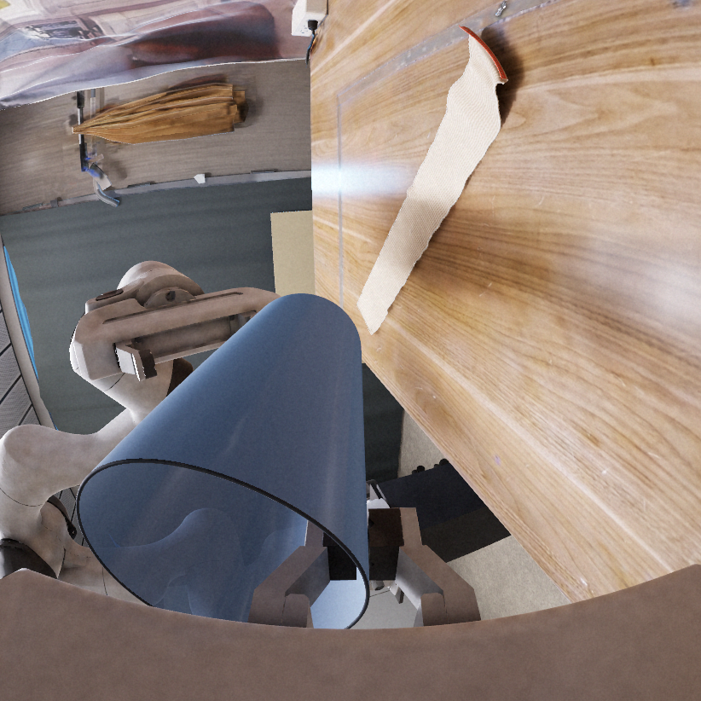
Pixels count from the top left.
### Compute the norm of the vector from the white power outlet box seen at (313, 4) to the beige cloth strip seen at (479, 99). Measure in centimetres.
Approximately 56 cm.

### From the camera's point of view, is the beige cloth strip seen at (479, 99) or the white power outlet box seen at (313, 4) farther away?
It's the white power outlet box.

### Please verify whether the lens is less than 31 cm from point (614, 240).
yes

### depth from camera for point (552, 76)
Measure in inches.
8 in.

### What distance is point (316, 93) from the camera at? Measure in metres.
It's roughly 0.74 m from the lens.

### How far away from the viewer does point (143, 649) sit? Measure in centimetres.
It's about 6 cm away.

